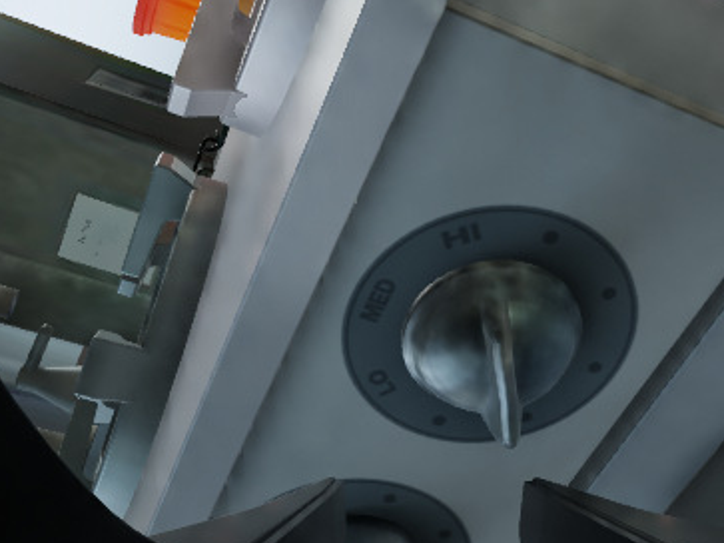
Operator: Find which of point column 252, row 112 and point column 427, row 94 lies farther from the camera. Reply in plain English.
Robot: Point column 252, row 112 is further.
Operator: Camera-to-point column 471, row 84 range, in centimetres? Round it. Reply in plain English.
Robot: 13 cm, roughly.
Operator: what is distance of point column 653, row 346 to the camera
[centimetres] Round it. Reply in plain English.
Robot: Roughly 17 cm.
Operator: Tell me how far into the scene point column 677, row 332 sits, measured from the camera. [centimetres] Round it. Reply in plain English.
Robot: Close to 17 cm.
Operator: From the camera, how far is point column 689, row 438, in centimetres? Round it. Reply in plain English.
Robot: Roughly 18 cm from the viewpoint.
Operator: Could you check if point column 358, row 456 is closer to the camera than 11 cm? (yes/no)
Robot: No.
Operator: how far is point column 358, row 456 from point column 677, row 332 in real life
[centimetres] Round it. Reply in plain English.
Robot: About 7 cm.
